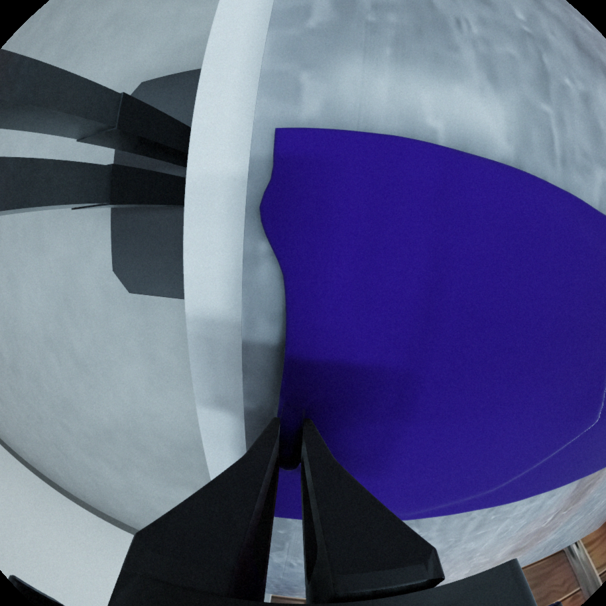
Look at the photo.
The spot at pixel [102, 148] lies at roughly 79.2 cm from the camera.
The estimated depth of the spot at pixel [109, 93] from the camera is 19.6 cm.
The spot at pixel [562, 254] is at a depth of 8.1 cm.
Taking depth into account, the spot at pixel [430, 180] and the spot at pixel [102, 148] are 125.2 cm apart.
